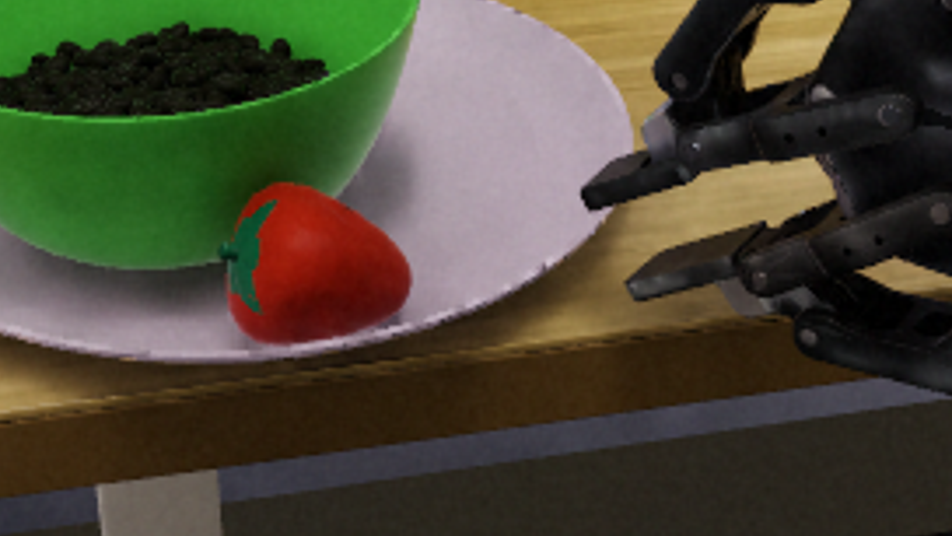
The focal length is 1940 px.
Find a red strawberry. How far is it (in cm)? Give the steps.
Location: (309, 278)
Opposite edges: (234, 229), (377, 324)
Size in the image = sqrt((377 - 234)^2 + (324 - 229)^2) = 172 px
Actual size ≈ 4.6 cm
Depth = focal length * actual size / size in the image = 1940 * 4.6 / 172 = 51.9 cm
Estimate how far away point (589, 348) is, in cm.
54.4
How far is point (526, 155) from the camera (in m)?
0.621
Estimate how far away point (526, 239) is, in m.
0.575
